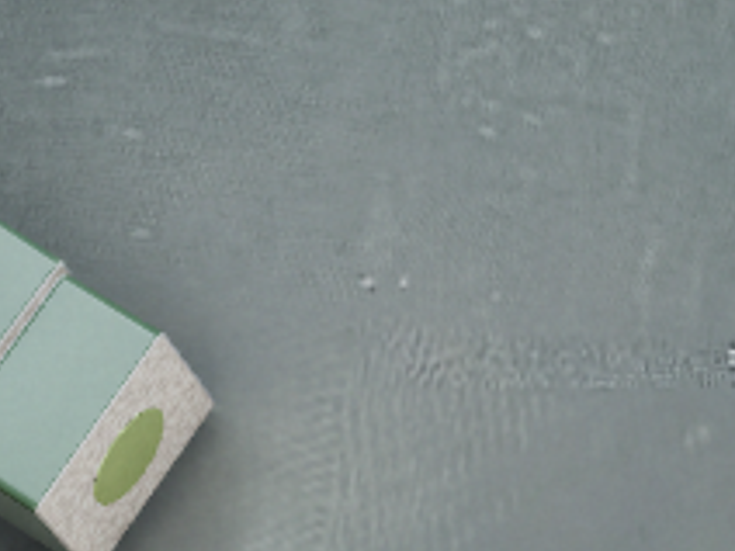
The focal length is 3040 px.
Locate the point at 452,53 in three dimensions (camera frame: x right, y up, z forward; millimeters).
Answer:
(15, 39, 536)

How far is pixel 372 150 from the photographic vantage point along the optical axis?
1.746ft

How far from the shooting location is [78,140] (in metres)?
0.543

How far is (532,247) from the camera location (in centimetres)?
52.0

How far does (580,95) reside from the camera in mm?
529

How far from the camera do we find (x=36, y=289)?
491 mm

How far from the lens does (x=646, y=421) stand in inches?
19.89

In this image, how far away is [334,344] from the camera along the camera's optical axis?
1.706 feet

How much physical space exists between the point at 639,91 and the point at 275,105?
6.4 cm

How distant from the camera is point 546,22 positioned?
0.535 m

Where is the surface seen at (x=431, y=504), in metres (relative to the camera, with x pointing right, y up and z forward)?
(0.011, -0.038, 0.506)

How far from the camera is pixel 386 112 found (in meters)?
0.534

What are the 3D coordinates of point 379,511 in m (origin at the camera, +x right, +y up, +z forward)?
(0.002, -0.039, 0.508)
